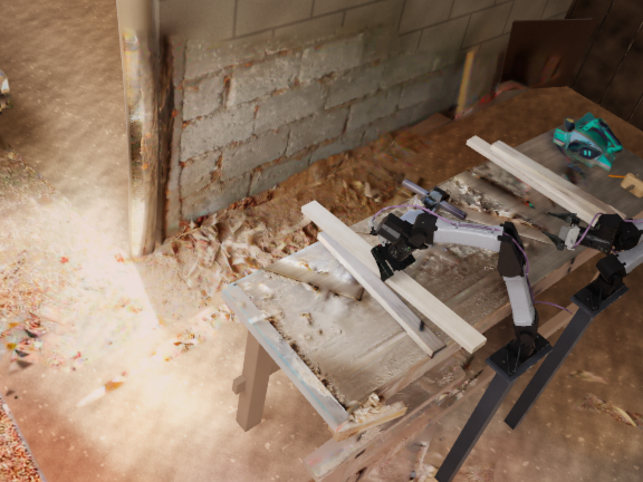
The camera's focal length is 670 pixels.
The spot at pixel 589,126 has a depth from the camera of 2.8 m.
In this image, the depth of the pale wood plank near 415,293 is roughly 2.0 m.
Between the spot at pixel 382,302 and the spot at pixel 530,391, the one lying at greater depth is the spot at pixel 530,391.
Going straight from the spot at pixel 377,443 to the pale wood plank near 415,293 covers 0.9 m.
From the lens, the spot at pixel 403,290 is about 2.0 m away.
